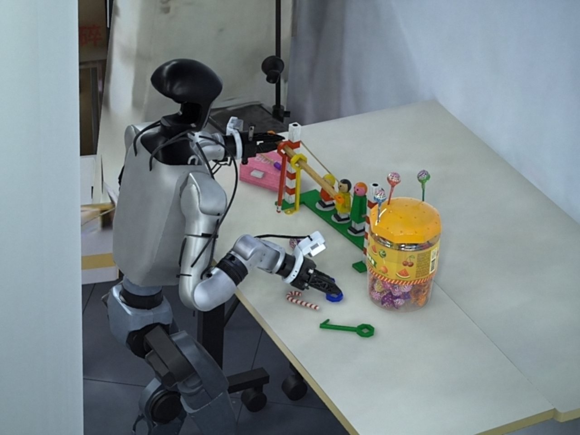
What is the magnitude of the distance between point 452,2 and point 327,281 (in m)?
1.019

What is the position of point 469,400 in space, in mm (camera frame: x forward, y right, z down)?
(3897, 354, 361)

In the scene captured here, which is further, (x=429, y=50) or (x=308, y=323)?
(x=429, y=50)

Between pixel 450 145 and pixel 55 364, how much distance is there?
2.688 metres

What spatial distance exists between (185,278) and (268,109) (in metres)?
1.630

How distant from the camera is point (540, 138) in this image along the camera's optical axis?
14.946 ft

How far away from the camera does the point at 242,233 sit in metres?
4.383

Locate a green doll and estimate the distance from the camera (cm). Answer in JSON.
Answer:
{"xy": [359, 200], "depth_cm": 434.6}

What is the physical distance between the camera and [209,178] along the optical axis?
397.9 centimetres

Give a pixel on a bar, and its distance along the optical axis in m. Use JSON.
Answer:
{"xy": [335, 197], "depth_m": 4.130}

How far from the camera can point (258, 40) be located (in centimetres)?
526.7

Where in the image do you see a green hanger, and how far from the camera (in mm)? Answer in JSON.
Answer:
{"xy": [323, 324], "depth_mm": 4080}

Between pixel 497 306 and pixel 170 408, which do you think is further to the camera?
pixel 170 408

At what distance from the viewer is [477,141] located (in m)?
4.790

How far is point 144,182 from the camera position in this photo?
4.031 metres

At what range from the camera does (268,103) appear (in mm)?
5477

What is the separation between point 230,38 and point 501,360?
1.527 meters

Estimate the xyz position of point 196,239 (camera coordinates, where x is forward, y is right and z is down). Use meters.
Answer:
(3.925, -0.185, 0.043)

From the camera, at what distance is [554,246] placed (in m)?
4.397

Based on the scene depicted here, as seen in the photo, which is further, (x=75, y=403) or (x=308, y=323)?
(x=308, y=323)
